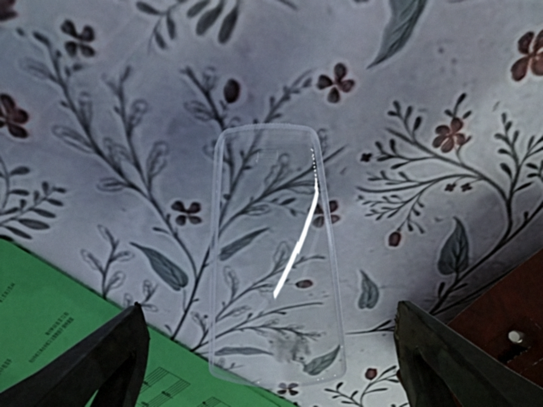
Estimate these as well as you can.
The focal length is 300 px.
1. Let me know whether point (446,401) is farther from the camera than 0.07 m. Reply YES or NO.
YES
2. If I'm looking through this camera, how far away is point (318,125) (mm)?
approx. 117 mm
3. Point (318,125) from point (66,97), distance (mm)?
approx. 98 mm
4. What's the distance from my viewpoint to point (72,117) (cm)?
approx. 11.8 cm
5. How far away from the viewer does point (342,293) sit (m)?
approx. 0.156 m
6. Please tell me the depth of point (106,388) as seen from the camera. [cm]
approx. 8.6 cm
